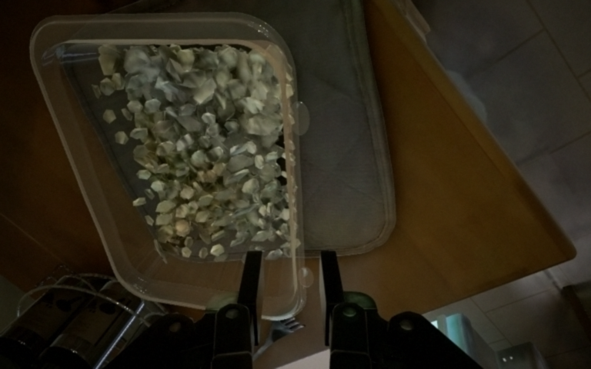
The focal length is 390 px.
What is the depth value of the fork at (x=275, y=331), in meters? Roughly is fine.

About 0.38 m from the camera.

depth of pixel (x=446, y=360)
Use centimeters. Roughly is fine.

About 11 cm.

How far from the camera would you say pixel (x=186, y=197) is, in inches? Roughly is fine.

Roughly 10 in.

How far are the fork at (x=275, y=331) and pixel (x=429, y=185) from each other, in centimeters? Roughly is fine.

I'd say 22 cm.

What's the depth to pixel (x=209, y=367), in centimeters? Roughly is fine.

Estimated at 13 cm.

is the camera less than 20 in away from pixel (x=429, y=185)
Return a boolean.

true

